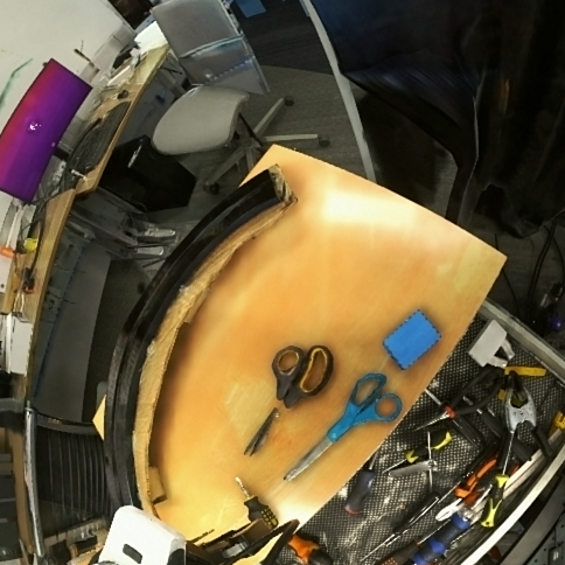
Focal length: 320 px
The distance between the camera and the open drawer at pixel (520,337) comes out to 0.395 m.
Comparing the grey chair at pixel (211,53) with the black curved track at pixel (127,425), the nearer to the camera is the black curved track.
The camera sees the black handled scissors at pixel (283,381) at a depth of 0.422 m.
